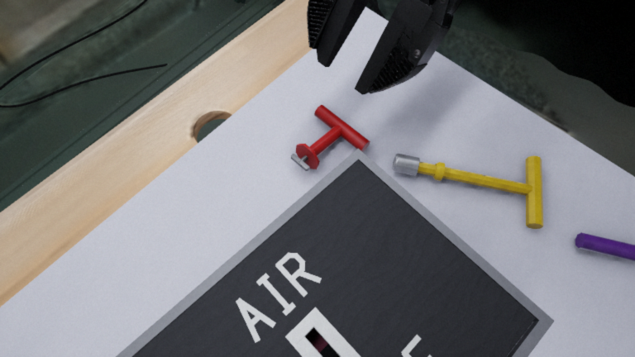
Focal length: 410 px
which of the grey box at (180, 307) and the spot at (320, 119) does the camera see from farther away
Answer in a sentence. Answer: Looking at the grey box at (180, 307) and the spot at (320, 119), the one further back is the spot at (320, 119).
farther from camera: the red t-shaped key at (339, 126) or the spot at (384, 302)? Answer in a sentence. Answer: Of the red t-shaped key at (339, 126) and the spot at (384, 302), the one sitting further away is the red t-shaped key at (339, 126).
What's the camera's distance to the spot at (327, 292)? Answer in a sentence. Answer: Seen from the camera, the spot at (327, 292) lies at a depth of 22.4 cm.
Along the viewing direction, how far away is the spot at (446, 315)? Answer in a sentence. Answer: The range from the camera to the spot at (446, 315) is 22.0 cm.
